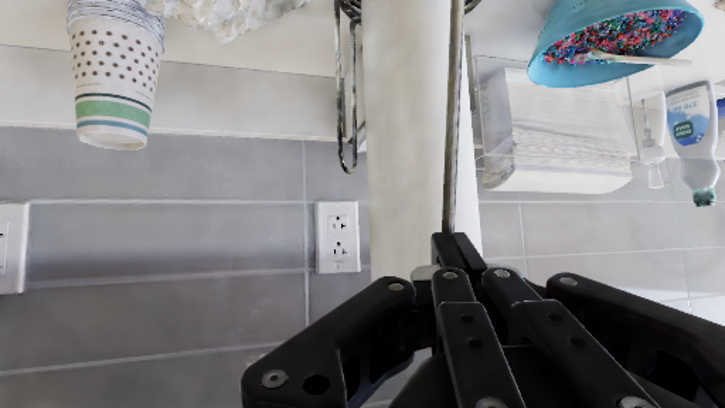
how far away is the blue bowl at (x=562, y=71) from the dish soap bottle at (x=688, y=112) 35.9 cm
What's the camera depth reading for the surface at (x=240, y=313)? 53.7 cm
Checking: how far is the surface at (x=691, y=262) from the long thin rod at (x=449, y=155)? 95.7 cm
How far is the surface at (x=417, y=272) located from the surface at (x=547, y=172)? 52.3 cm
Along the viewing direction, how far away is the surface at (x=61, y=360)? 47.0 cm
